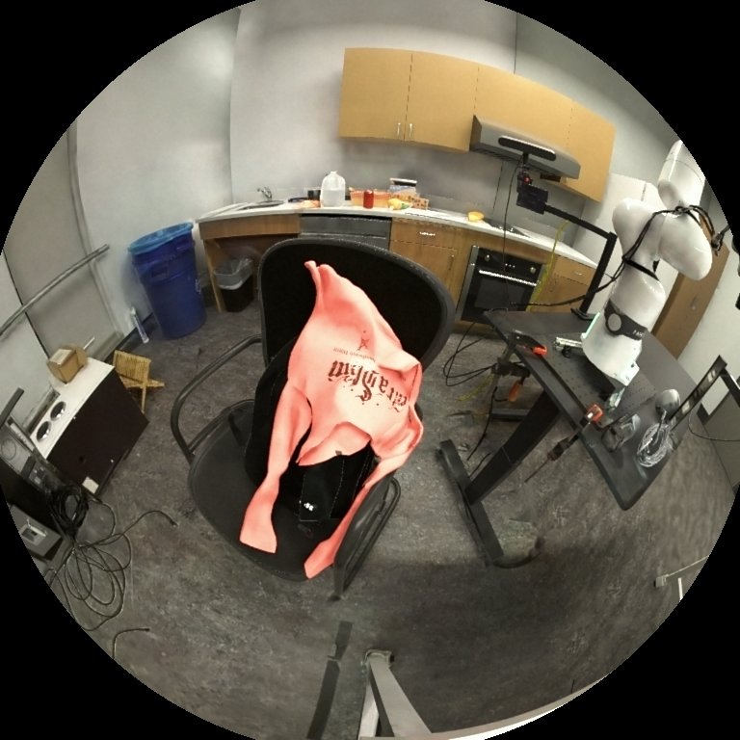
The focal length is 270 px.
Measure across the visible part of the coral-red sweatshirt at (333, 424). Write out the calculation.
Physical size ≈ 30.4 cm
Edge pixels: (276, 411), (417, 444)
Size in the image = √((417 - 276)² + (444 - 411)²) = 145 px
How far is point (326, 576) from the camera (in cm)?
80.0
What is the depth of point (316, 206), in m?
1.470
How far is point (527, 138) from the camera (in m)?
1.019
